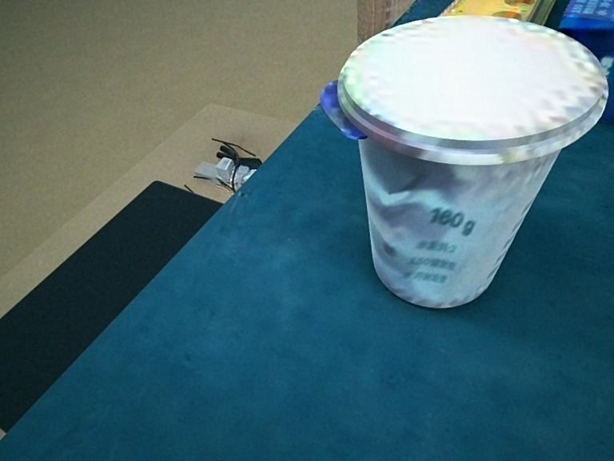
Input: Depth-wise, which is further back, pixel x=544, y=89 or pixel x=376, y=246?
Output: pixel x=376, y=246
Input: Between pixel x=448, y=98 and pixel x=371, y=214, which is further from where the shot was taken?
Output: pixel x=371, y=214
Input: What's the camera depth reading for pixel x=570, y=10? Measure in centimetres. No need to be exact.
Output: 23
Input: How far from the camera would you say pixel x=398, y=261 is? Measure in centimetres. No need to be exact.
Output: 17
